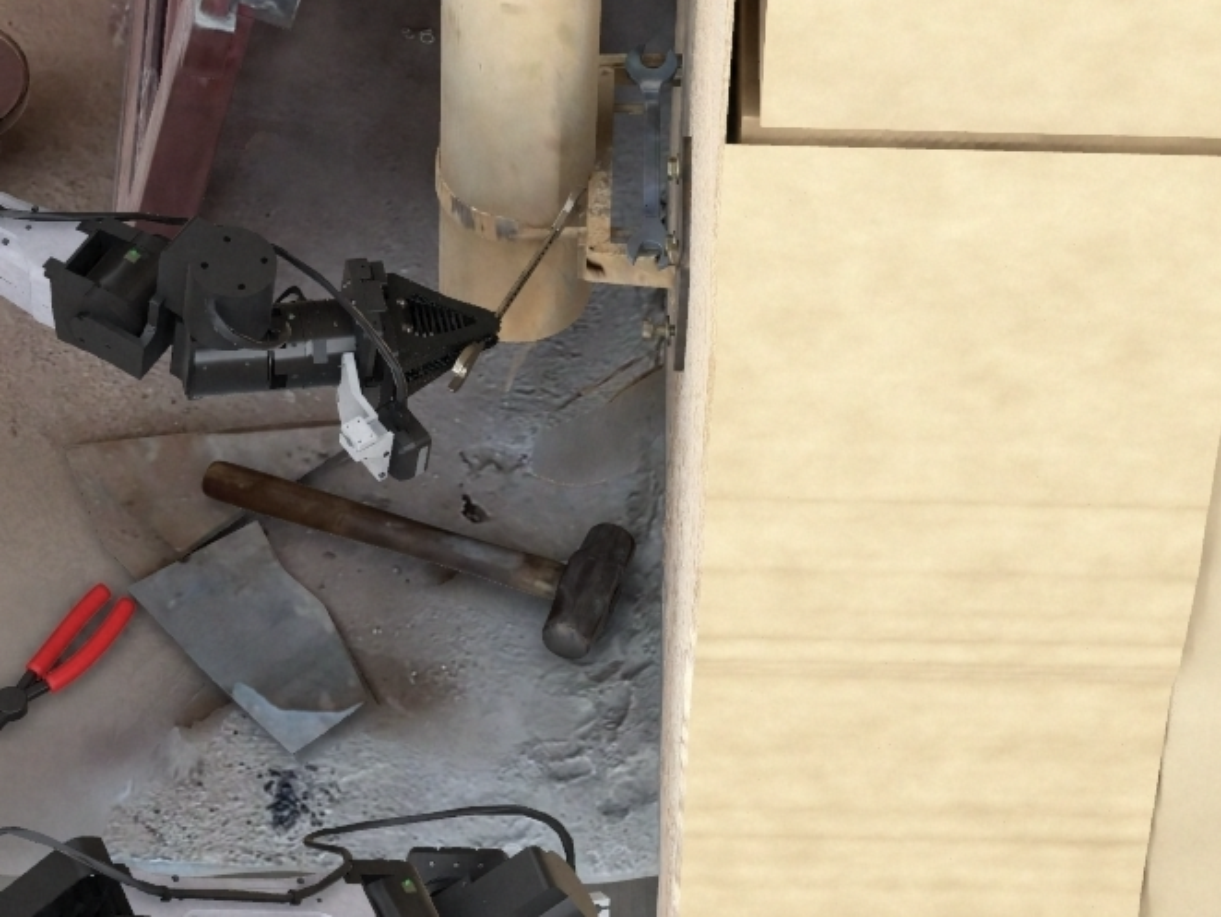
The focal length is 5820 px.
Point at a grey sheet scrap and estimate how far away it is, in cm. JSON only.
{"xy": [272, 672], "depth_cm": 413.7}
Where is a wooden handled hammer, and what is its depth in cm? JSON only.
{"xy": [611, 547], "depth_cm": 420.0}
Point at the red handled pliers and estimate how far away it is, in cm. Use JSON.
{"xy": [15, 696], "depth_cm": 411.3}
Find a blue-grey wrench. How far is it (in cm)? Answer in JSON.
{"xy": [651, 109], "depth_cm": 402.3}
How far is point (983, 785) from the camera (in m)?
3.71
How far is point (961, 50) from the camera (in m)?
3.19
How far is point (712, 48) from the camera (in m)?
3.38
